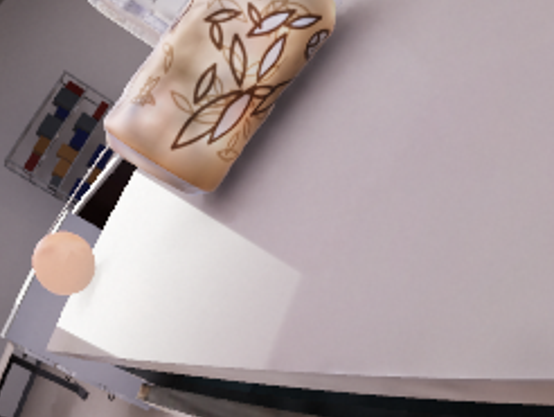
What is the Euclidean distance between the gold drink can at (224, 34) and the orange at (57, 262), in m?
About 0.275 m apart.

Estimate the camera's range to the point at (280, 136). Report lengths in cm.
It's 21.5 cm away.

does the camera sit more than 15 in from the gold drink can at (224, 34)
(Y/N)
N.

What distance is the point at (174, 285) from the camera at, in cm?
22.2 cm, roughly.

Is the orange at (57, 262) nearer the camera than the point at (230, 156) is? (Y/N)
N.

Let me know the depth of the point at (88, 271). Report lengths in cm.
That's 42.1 cm.

